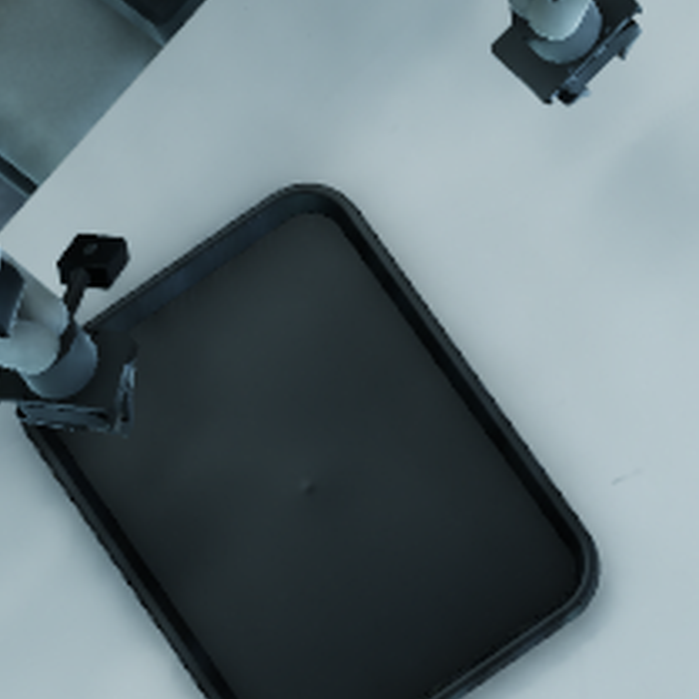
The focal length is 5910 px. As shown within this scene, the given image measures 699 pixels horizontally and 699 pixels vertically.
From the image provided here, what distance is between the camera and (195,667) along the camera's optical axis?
445.4 cm

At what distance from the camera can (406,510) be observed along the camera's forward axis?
4.48 m

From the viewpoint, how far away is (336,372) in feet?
14.84

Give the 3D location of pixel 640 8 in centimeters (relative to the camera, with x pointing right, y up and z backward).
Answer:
(21.6, 25.3, -438.5)

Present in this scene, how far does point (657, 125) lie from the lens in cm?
454.5

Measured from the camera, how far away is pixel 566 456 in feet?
14.70

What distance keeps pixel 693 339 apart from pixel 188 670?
458mm

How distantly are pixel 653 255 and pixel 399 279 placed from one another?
0.20 metres

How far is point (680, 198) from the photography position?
14.844ft

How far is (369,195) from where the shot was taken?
457.0 centimetres

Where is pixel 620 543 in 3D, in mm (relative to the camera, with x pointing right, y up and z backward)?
(204, -146, -4453)

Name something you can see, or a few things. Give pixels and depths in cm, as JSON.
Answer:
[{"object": "black tray", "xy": [352, 523], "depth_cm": 448.4}]

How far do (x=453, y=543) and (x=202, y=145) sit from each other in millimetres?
387

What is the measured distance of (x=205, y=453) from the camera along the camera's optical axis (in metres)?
4.52

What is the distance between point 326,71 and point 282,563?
1.307 feet
